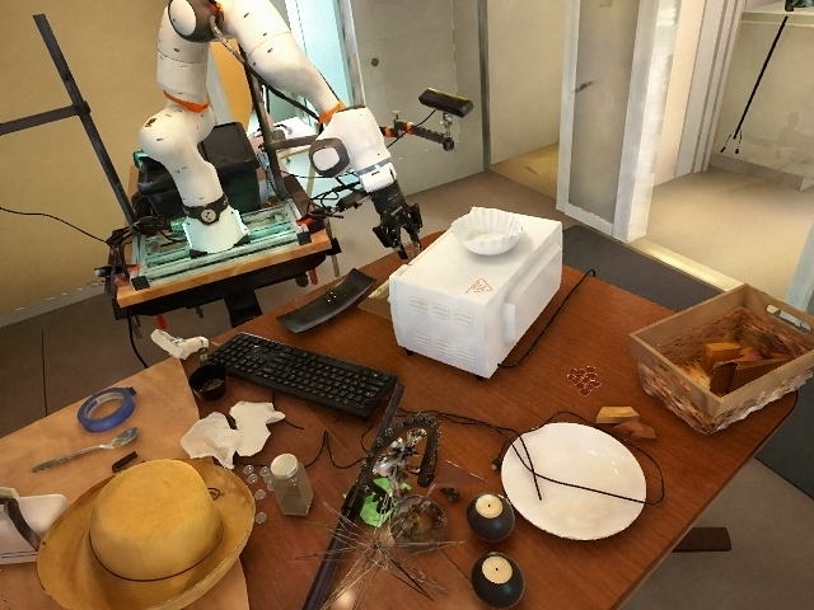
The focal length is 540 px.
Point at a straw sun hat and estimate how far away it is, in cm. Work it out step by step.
Location: (122, 542)
Opposite edges: (44, 534), (250, 534)
Span in the image = 250 - 44 = 206 px
Real span ≈ 31.0 cm
Distance from the camera = focal length · real span / span in the image = 540 · 31.0 / 206 = 81.3 cm
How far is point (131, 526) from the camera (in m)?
0.753
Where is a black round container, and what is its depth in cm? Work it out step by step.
Location: (200, 376)
Opposite edges: (192, 389), (220, 364)
Span in the image = √((220 - 192)² + (389 - 364)²) = 38 px
Real span ≈ 7.7 cm
Distance from the camera = focal length · real span / span in the image = 540 · 7.7 / 38 = 109.4 cm
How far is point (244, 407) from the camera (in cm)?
108.5
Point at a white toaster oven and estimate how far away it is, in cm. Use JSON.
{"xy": [439, 290], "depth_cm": 103.3}
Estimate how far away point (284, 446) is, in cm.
102.2
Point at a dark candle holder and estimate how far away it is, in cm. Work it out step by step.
Location: (490, 586)
Opposite edges: (470, 580), (523, 580)
Span in the image = 523 - 470 = 53 px
Real span ≈ 7.1 cm
Distance from the camera = focal length · real span / span in the image = 540 · 7.1 / 53 = 72.3 cm
